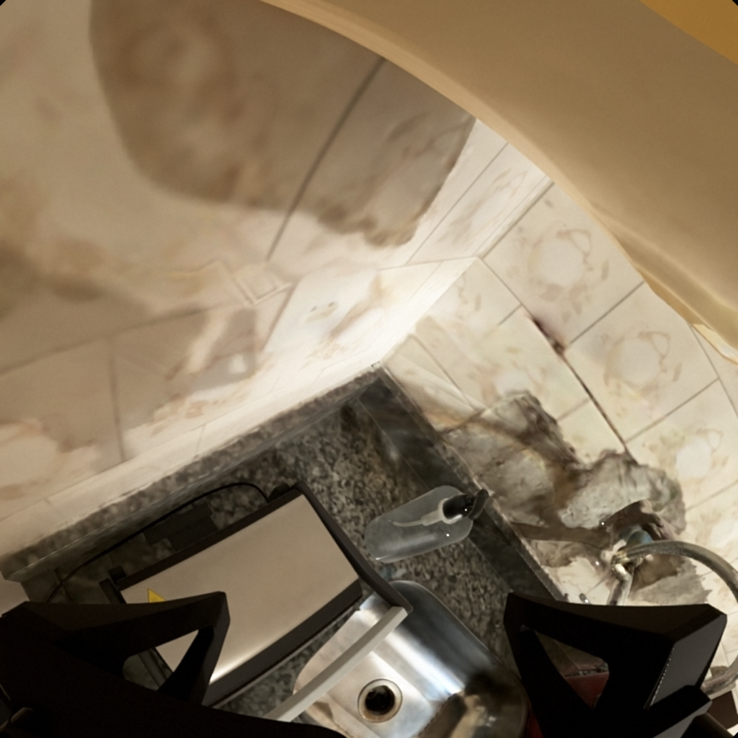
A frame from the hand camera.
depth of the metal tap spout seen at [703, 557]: 24.4 cm.
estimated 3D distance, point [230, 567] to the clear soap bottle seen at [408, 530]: 21.9 cm.
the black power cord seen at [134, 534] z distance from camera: 31.8 cm.
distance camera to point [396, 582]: 48.4 cm.
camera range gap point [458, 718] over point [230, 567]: 17.1 cm.
